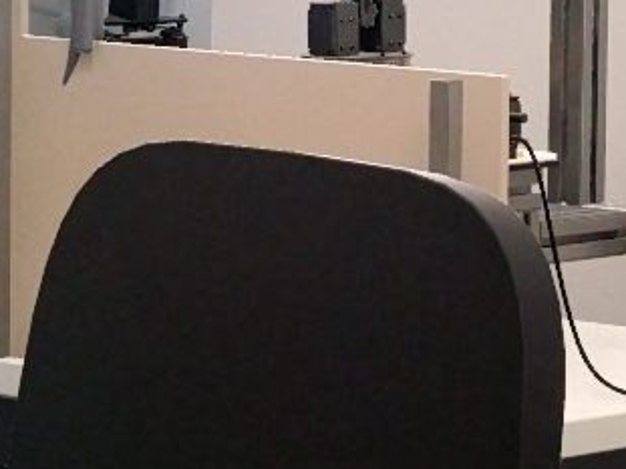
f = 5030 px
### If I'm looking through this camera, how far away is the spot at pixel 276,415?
2.78 m

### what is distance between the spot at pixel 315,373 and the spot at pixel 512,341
0.16 m

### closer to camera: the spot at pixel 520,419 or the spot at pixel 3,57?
The spot at pixel 520,419

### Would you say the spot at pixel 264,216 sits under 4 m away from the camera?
Yes

